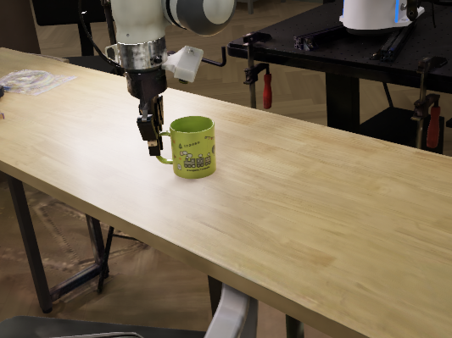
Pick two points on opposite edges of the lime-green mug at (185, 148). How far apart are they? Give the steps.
Physical size ≈ 12.3 cm
Endpoints: (185, 116), (185, 178)
Size in pixels = 178 − 116 = 62 px
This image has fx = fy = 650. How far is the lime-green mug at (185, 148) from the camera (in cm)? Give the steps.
Depth = focal length × physical size / size in pixels = 650 × 12.3 / 62 = 129.0 cm
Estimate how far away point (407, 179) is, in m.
1.145
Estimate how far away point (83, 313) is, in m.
1.999
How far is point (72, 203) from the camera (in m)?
1.249
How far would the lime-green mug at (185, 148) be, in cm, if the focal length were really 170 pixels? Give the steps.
Depth = focal length × physical size / size in pixels = 170 × 12.3 / 62 = 33.7 cm
